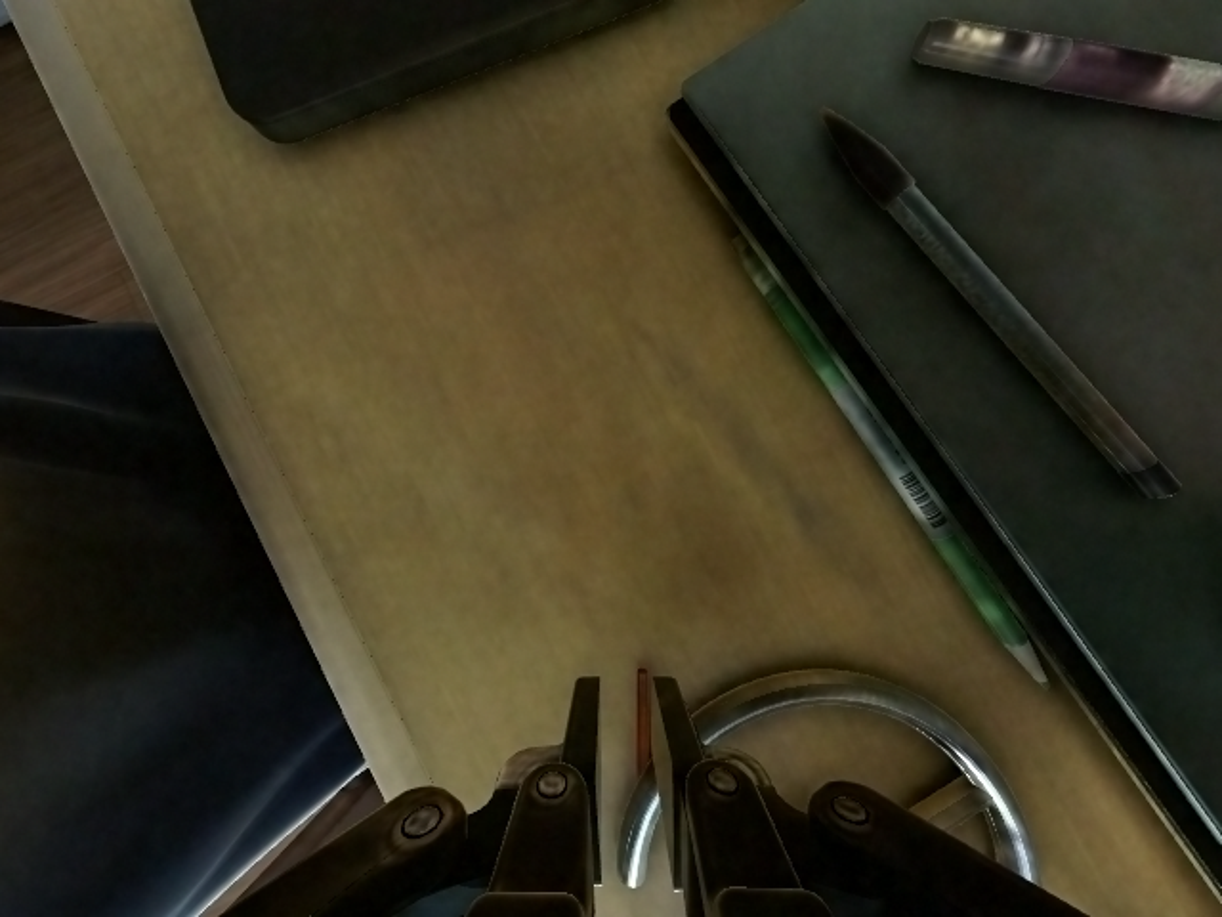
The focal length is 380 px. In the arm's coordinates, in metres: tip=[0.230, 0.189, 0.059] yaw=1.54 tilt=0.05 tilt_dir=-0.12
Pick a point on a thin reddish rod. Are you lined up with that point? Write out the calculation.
Thin reddish rod: at (640, 688)
Going straight down, the gripper lands at: (623, 663)
Error right in the picture ~ 0.005 m
Error up in the picture ~ -0.007 m
Picture right, in the arm's axes = (cos(yaw), sin(yaw)) = (cos(1.54), sin(1.54)) = (0.031, 1.000)
Picture up, in the arm's axes = (-sin(yaw), cos(yaw)) = (-1.000, 0.031)
Move = error right * picture right + error up * picture up = 0.005 * (0.031, 1.000) + (-0.007) * (-1.000, 0.031) = (0.007, 0.005) m
Goal = tip + move = (0.230, 0.189) + (0.007, 0.005) = (0.237, 0.194) m
Distance to move = sqrt(0.007**2 + 0.005**2) = 0.009 m
Lined up (within 0.02 m)? 0.009 < 0.02, so yes
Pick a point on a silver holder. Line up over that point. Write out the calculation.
Silver holder: at (791, 686)
Going straight down, the gripper lands at: (623, 663)
Error right in the picture ~ 0.054 m
Error up in the picture ~ -0.003 m
Picture right, in the arm's axes = (cos(yaw), sin(yaw)) = (cos(1.54), sin(1.54)) = (0.031, 1.000)
Picture up, in the arm's axes = (-sin(yaw), cos(yaw)) = (-1.000, 0.031)
Move = error right * picture right + error up * picture up = 0.054 * (0.031, 1.000) + (-0.003) * (-1.000, 0.031) = (0.005, 0.054) m
Goal = tip + move = (0.230, 0.189) + (0.005, 0.054) = (0.235, 0.243) m
Distance to move = sqrt(0.005**2 + 0.054**2) = 0.054 m
Already lined up (within 0.02 m)? 0.054 >= 0.02, so no
